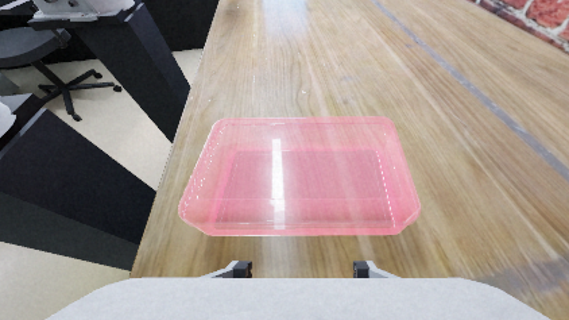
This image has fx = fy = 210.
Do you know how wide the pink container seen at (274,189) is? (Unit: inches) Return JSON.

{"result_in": 4.7}

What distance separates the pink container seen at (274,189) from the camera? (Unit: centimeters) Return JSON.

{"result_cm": 17.9}

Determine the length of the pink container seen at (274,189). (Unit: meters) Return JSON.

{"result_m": 0.197}

